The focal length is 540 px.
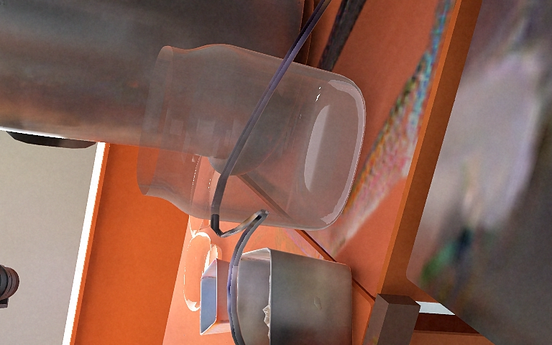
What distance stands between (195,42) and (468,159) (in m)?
0.331

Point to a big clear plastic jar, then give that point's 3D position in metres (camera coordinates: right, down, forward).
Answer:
(208,166), at (-0.056, -0.005, 0.449)

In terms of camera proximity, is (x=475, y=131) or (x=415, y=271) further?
(x=415, y=271)

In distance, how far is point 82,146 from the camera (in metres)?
0.826

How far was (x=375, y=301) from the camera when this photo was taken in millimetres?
441

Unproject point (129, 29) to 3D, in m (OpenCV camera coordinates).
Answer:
(-0.151, -0.146, 0.555)

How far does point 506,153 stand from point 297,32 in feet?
1.103

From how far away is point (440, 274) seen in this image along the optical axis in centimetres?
37.6

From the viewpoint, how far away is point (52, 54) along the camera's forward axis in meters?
0.546

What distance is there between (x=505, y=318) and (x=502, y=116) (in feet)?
0.409

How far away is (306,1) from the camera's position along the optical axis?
2.093ft

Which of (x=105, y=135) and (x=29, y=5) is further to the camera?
(x=105, y=135)

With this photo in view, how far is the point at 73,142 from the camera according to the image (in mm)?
813

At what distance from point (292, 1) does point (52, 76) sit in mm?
272

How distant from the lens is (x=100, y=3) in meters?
0.538

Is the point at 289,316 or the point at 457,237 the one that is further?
the point at 289,316

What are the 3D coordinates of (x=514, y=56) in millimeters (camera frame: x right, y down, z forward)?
(151, -74, 344)

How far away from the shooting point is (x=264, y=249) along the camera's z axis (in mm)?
461
